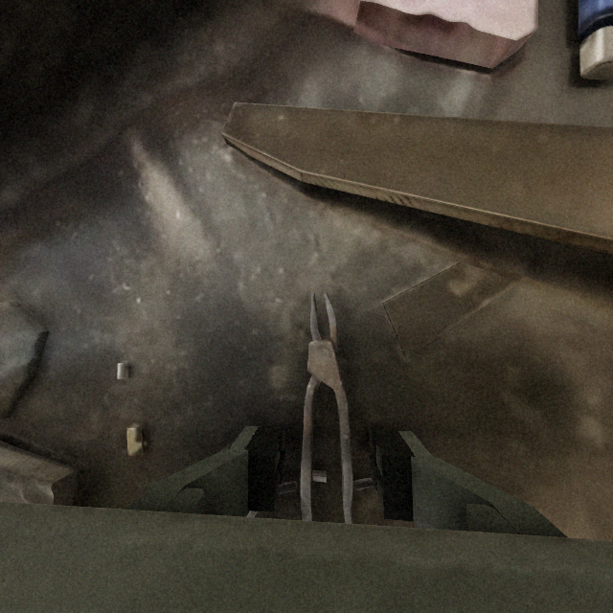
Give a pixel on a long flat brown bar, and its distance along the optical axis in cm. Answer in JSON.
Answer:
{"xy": [517, 196], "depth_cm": 5.8}

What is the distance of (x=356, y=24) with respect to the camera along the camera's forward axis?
0.275 ft

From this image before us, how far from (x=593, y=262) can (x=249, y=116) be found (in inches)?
6.00

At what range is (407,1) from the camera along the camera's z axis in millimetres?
78

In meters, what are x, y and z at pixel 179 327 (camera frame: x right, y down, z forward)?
(-0.056, 0.009, 0.093)

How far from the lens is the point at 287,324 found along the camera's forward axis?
3.56 inches

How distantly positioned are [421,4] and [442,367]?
13.8cm

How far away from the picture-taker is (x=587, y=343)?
0.083 metres

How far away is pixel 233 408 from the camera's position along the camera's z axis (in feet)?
0.296

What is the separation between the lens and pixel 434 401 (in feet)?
0.285

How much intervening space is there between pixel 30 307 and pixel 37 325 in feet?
0.035

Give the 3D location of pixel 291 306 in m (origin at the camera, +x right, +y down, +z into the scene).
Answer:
(-0.006, 0.000, 0.090)

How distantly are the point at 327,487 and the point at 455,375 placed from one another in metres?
0.070

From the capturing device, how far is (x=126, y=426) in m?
0.091

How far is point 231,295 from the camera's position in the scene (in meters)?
0.093
